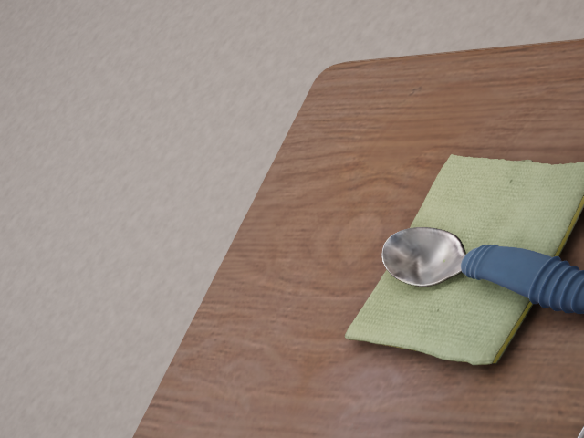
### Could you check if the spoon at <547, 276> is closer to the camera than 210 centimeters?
yes

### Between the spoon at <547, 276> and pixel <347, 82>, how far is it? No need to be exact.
27 centimeters

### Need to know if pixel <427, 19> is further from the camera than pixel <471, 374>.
yes

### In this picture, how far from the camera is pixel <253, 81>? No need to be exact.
246 centimeters

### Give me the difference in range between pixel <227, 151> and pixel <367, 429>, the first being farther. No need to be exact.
148 centimeters

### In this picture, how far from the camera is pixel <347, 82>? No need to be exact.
111 centimeters

